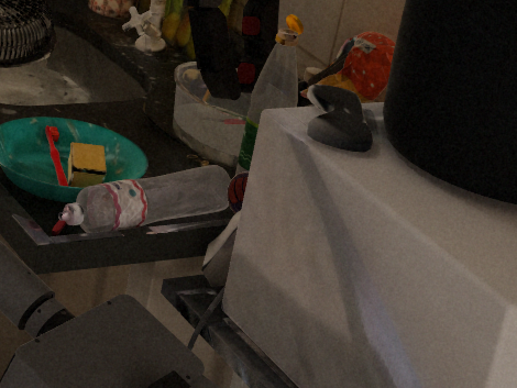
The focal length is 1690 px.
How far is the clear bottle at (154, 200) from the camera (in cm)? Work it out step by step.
Actual size ≈ 5.8 cm
Opposite edges: (150, 176), (158, 220)
Apparent size = √((158 − 150)² + (220 − 176)²) = 45 px
Distance = focal length × actual size / apparent size = 1690 × 5.8 / 45 = 217.8 cm
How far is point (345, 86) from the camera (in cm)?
231.7
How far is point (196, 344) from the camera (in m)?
2.297
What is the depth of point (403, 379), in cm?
179.1
